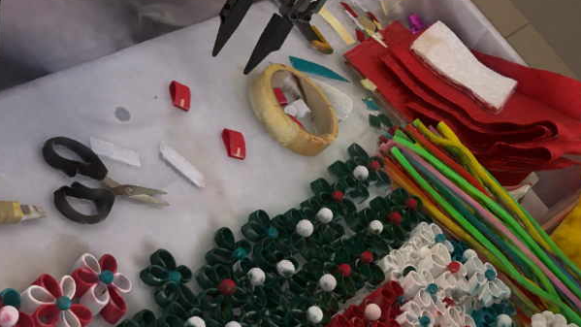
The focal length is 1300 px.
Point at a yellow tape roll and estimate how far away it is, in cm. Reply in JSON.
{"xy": [315, 143], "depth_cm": 117.7}
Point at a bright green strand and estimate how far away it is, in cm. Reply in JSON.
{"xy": [444, 170], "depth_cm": 125.6}
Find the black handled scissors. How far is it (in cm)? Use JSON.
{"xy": [84, 193], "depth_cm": 93.6}
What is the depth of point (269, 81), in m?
1.190
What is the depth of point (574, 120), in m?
1.421
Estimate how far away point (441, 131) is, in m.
1.306
